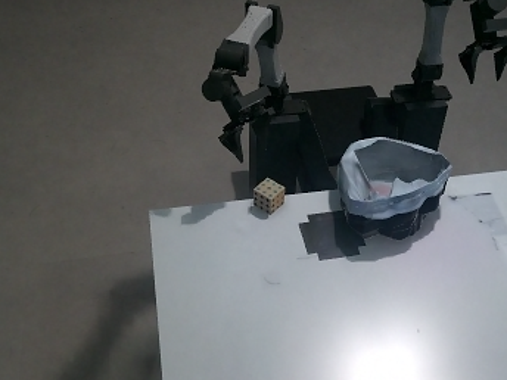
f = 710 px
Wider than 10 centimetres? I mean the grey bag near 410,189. Yes
